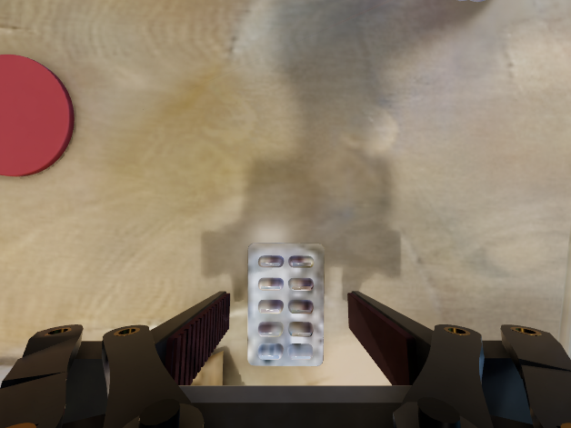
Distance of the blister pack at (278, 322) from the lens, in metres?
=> 0.166 m.
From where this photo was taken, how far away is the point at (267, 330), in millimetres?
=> 158 mm.
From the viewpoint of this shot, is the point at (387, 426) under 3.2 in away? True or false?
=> True.
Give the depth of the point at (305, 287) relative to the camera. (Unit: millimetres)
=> 156 mm.
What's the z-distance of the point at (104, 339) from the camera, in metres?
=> 0.057 m.
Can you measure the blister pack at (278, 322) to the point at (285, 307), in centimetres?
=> 1.2 cm.
